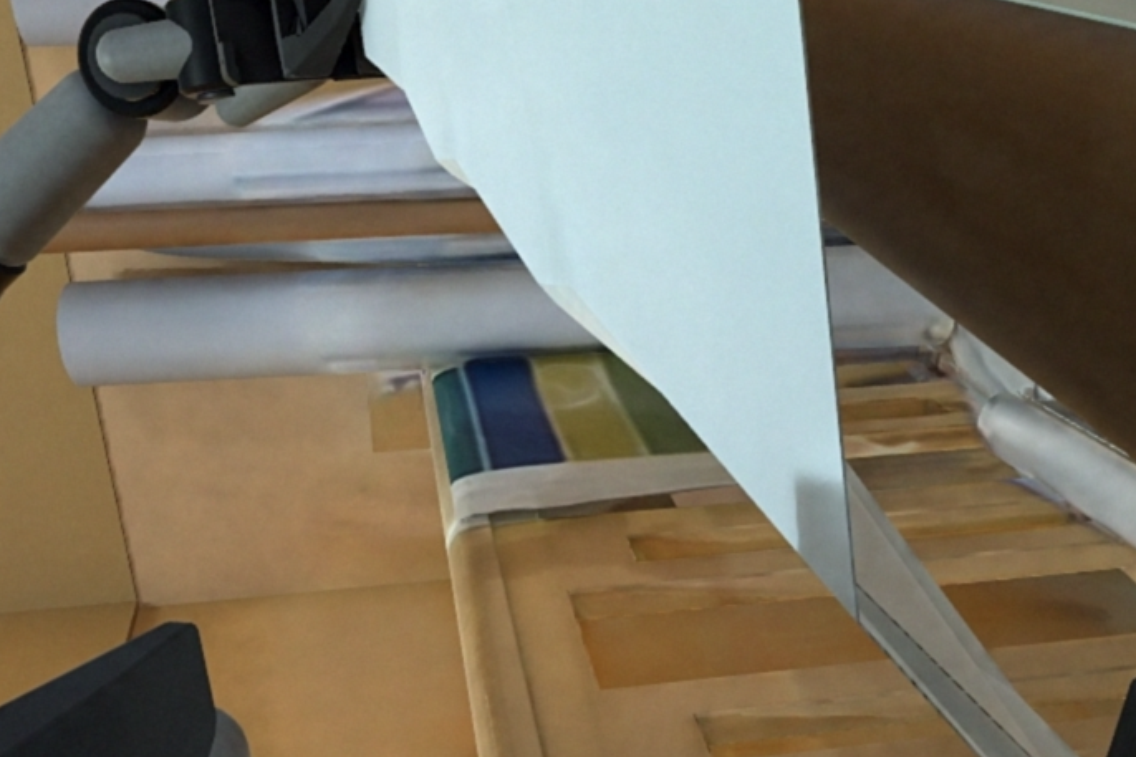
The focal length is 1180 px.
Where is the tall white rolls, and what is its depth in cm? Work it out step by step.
Position in the image: (394, 330)
Edges: (332, 270), (337, 374)
Size in the image = √((337 − 332)² + (374 − 270)²) = 104 px
Real size ≈ 15.2 cm
Depth = focal length × real size / size in the image = 1180 × 15.2 / 104 = 172.5 cm
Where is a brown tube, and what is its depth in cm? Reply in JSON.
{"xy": [345, 224], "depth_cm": 157.6}
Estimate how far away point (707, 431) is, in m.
0.15
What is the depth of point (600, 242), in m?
0.18
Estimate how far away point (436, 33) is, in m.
0.31
